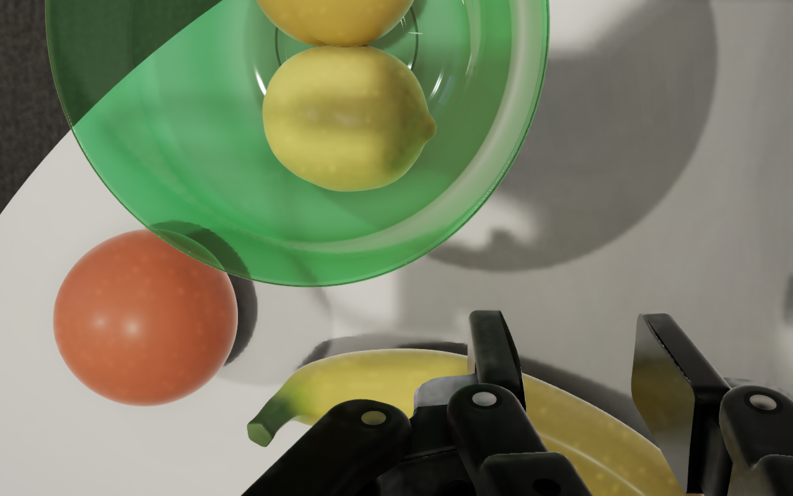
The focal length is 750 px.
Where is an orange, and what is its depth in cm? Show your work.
Position in the image: (142, 349)
Endpoints: (64, 278), (221, 367)
Size in pixels = sqrt((221 - 64)**2 + (367 - 278)**2) = 180 px
Real size ~ 6.9 cm
Depth = focal length * real size / size in pixels = 750 * 6.9 / 180 = 28.8 cm
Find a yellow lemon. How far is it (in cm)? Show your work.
Position in the image: (342, 98)
Endpoints: (270, 148), (421, 87)
Size in pixels = sqrt((421 - 270)**2 + (148 - 87)**2) = 163 px
Real size ~ 5.8 cm
Depth = focal length * real size / size in pixels = 750 * 5.8 / 163 = 26.7 cm
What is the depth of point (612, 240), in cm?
30.5
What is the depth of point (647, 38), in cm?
28.2
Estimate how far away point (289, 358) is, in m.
0.343
